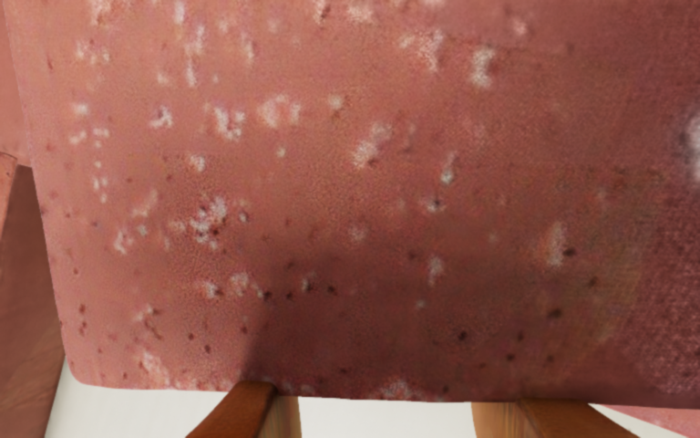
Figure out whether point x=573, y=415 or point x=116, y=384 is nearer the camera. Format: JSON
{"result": "point x=573, y=415"}

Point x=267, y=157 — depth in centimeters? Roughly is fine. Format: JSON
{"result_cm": 10}

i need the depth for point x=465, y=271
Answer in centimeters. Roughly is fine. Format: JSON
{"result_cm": 9}

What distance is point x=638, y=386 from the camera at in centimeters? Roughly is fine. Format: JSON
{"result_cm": 9}

